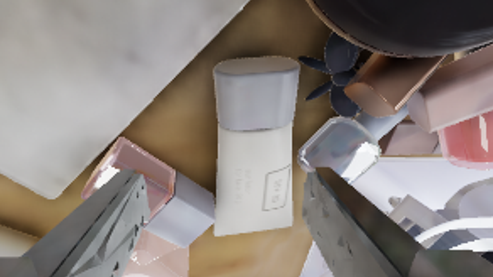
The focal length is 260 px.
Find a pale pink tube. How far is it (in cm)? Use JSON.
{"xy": [461, 80], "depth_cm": 9.2}
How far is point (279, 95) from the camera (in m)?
0.10
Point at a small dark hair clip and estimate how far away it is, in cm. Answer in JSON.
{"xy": [340, 61], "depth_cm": 10.5}
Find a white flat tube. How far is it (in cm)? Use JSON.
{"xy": [243, 164], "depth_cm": 12.4}
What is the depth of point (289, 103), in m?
0.11
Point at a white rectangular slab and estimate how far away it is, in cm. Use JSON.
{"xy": [107, 10], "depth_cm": 9.2}
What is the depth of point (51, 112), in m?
0.11
